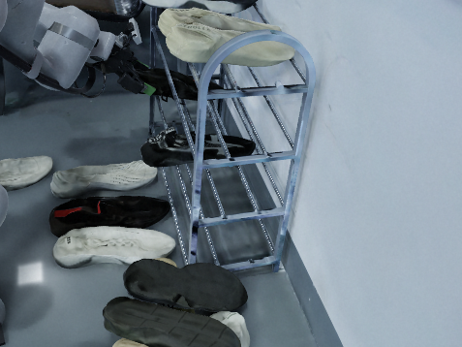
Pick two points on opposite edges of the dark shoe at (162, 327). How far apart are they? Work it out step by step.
Real span ≈ 26.2 cm
Endpoints: (103, 317), (240, 342)
Span in the image = √((240 - 103)² + (342 - 317)²) = 139 px
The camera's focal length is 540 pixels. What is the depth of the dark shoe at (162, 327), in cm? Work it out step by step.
Depth = focal length · real span / span in the image = 540 · 26.2 / 139 = 101.8 cm
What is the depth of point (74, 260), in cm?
119.6
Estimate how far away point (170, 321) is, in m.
1.046
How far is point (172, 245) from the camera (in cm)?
127.5
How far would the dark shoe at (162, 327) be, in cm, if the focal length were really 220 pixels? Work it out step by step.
Depth = focal length · real span / span in the image = 220 · 26.2 / 139 = 41.5 cm
